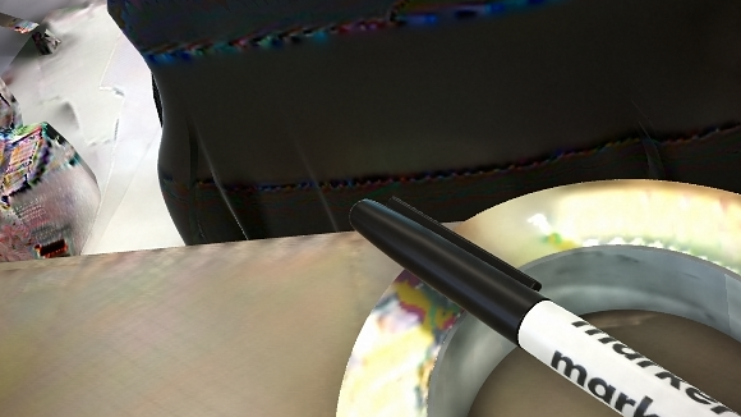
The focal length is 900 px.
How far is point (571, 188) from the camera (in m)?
0.216
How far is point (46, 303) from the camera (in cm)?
28.2
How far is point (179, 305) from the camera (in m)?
0.263
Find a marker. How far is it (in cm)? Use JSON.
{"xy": [645, 403], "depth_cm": 15.8}
